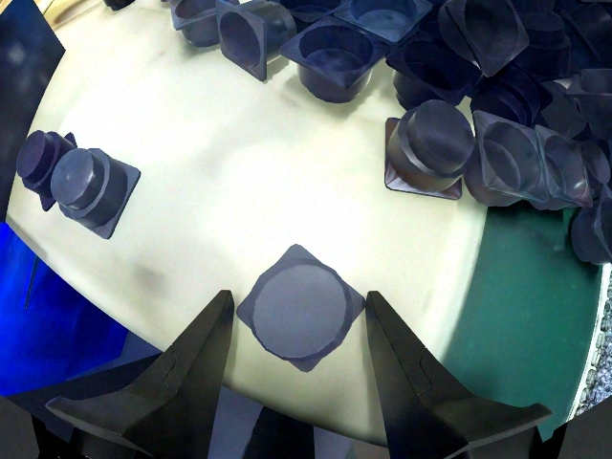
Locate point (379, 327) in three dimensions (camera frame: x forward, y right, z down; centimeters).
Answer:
(9.3, 2.5, 3.4)

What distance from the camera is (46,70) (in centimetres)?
15.6

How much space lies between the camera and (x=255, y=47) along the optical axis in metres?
0.159

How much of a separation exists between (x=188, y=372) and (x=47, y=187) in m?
0.151

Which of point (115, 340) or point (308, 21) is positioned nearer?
point (308, 21)

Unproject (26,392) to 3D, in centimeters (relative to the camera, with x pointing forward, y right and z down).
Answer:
(22.7, -40.4, 23.5)

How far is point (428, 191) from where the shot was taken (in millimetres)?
134

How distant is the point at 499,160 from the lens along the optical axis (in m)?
0.130

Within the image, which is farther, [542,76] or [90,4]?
[90,4]

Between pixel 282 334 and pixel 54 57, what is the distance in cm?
30.5

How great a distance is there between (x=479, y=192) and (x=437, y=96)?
5.1cm

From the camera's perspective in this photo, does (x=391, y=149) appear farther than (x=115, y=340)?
No

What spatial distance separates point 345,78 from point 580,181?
14.9 cm

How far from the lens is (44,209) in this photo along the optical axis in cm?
13.4

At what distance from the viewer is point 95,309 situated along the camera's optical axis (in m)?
0.542

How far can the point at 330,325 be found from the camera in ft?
0.312

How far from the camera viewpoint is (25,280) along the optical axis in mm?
294

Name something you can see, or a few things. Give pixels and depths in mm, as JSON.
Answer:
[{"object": "small dark container", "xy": [420, 158], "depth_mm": 118}, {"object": "small grey container", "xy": [317, 319], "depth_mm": 96}]
